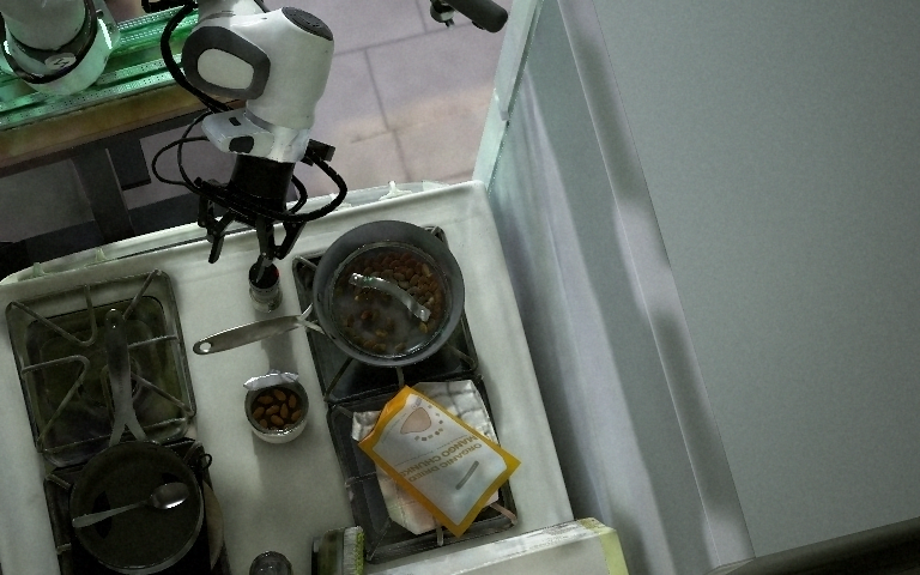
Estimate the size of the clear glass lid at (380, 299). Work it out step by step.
Actual size ≈ 16.7 cm
Edges: (328, 299), (450, 299)
Size in the image = 450 − 328 = 122 px
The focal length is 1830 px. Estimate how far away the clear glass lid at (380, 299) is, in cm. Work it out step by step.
Depth = focal length × actual size ÷ size in the image = 1830 × 16.7 ÷ 122 = 250.5 cm
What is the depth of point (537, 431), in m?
2.503
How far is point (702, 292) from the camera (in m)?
1.931
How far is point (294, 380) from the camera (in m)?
2.444
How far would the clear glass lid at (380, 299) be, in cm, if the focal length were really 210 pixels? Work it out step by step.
Depth = focal length × actual size ÷ size in the image = 210 × 16.7 ÷ 122 = 28.7 cm
